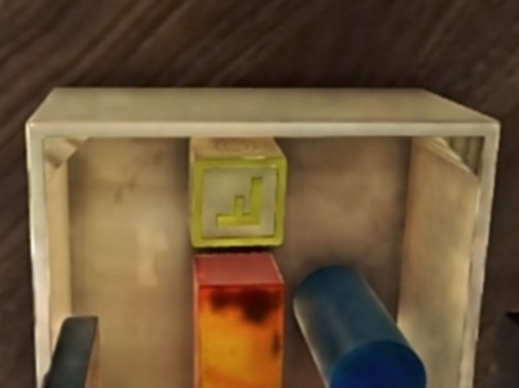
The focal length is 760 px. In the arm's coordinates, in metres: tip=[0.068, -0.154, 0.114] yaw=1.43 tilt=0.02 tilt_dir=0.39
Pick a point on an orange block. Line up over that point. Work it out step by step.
Orange block: at (253, 342)
Where the gripper would land: (246, 220)
Error right in the picture ~ 0.003 m
Error up in the picture ~ -0.043 m
Picture right, in the arm's axes = (cos(yaw), sin(yaw)) = (cos(1.43), sin(1.43)) = (0.140, 0.990)
Picture up, in the arm's axes = (-sin(yaw), cos(yaw)) = (-0.990, 0.140)
Move = error right * picture right + error up * picture up = 0.003 * (0.140, 0.990) + (-0.043) * (-0.990, 0.140) = (0.043, -0.003) m
Goal = tip + move = (0.068, -0.154) + (0.043, -0.003) = (0.111, -0.157) m
Length of the move = sqrt(0.043**2 + (-0.003)**2) = 0.043 m
Lined up before the move (within 0.02 m)? 0.043 >= 0.02, so no
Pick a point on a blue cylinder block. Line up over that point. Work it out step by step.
Blue cylinder block: at (387, 375)
Where the gripper would land: (246, 220)
Error right in the picture ~ 0.039 m
Error up in the picture ~ -0.039 m
Picture right, in the arm's axes = (cos(yaw), sin(yaw)) = (cos(1.43), sin(1.43)) = (0.140, 0.990)
Picture up, in the arm's axes = (-sin(yaw), cos(yaw)) = (-0.990, 0.140)
Move = error right * picture right + error up * picture up = 0.039 * (0.140, 0.990) + (-0.039) * (-0.990, 0.140) = (0.044, 0.033) m
Goal = tip + move = (0.068, -0.154) + (0.044, 0.033) = (0.112, -0.121) m
Length of the move = sqrt(0.044**2 + 0.033**2) = 0.055 m
Lined up before the move (within 0.02 m)? 0.055 >= 0.02, so no
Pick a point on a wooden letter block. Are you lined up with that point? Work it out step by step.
Wooden letter block: at (242, 201)
Where the gripper would land: (246, 220)
Error right in the picture ~ -0.002 m
Error up in the picture ~ 0.007 m
Picture right, in the arm's axes = (cos(yaw), sin(yaw)) = (cos(1.43), sin(1.43)) = (0.140, 0.990)
Picture up, in the arm's axes = (-sin(yaw), cos(yaw)) = (-0.990, 0.140)
Move = error right * picture right + error up * picture up = -0.002 * (0.140, 0.990) + 0.007 * (-0.990, 0.140) = (-0.007, -0.001) m
Goal = tip + move = (0.068, -0.154) + (-0.007, -0.001) = (0.061, -0.155) m
Length of the move = sqrt((-0.007)**2 + (-0.001)**2) = 0.007 m
Lined up (within 0.02 m)? 0.007 < 0.02, so yes
